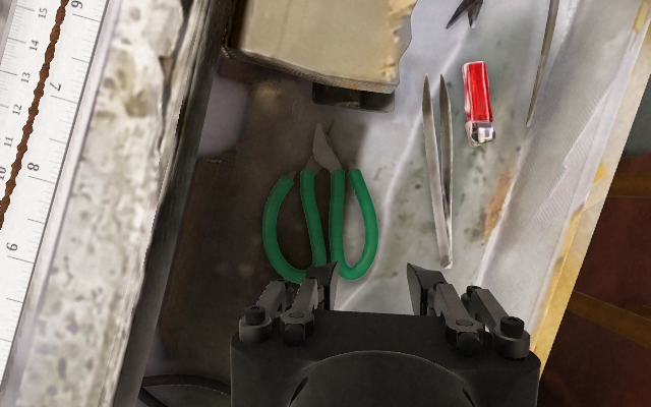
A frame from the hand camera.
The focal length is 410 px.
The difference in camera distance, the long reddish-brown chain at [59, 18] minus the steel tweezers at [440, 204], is -0.25 m.
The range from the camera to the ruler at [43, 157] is 0.12 m.
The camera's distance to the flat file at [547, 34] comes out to 0.38 m.
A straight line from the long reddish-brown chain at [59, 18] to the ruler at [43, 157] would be 0.04 m long.
